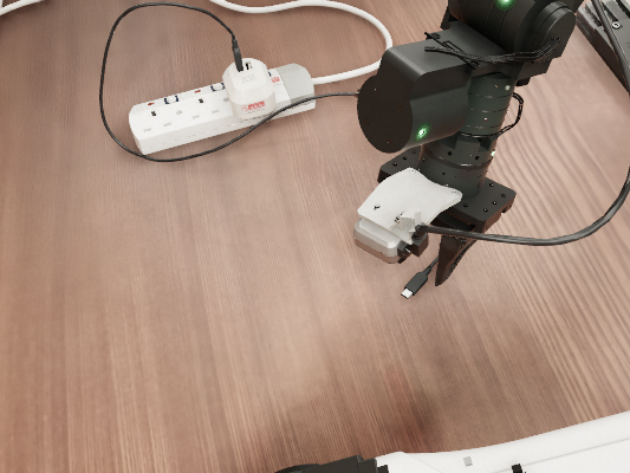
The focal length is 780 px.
[INFO] the spot at 437,182 compared to the cable plug at pixel 421,277, nearer: The spot at 437,182.
[INFO] more distant: the spot at 53,77 or the spot at 368,446: The spot at 53,77.
[INFO] proximity winner the spot at 10,364 vs the spot at 18,38: The spot at 10,364.
